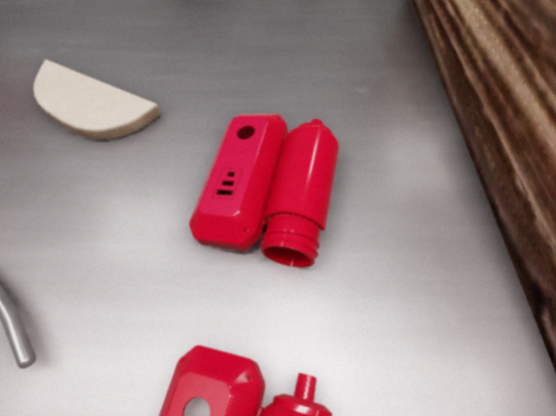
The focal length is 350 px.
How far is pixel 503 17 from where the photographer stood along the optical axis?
176 mm

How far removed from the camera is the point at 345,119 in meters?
0.24

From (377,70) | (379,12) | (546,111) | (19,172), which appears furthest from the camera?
(379,12)

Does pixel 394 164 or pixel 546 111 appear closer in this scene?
pixel 546 111

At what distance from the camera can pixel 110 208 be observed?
207mm

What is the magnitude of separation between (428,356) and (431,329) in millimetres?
13

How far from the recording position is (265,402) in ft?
0.54

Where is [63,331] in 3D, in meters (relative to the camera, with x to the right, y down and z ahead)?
(-0.107, 0.060, 0.176)

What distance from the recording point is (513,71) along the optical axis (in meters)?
0.17

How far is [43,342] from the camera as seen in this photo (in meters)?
0.17

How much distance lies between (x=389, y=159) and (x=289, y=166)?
3.02 inches

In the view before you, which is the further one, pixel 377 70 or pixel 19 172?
pixel 377 70

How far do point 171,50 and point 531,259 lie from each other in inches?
11.07

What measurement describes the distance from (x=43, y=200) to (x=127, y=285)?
0.268 feet

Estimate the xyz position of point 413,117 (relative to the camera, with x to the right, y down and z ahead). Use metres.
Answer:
(0.096, -0.065, 0.241)

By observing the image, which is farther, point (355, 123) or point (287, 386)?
point (355, 123)

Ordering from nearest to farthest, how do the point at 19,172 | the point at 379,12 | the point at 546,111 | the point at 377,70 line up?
the point at 546,111
the point at 19,172
the point at 377,70
the point at 379,12

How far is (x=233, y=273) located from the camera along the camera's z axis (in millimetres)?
190

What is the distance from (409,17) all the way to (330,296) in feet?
0.84

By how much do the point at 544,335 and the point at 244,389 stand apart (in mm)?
146

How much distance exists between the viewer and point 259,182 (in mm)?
190

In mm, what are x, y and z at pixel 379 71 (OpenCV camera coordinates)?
(79, -107, 262)

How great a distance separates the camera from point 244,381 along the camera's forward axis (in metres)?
0.15
